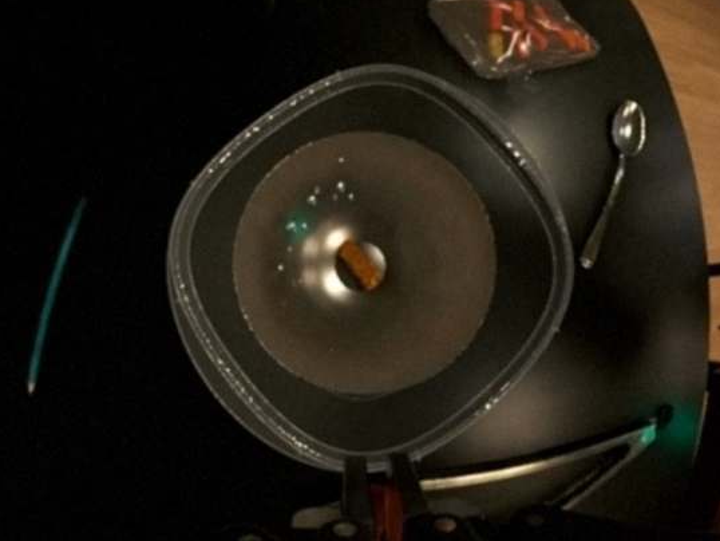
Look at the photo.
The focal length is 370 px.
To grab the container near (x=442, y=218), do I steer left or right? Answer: Right.
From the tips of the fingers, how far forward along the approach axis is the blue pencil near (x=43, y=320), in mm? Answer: Approx. 108 millimeters.
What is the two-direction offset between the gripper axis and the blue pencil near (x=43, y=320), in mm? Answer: Left 235 millimeters, then up 23 millimeters.
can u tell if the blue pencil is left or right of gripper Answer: Left.
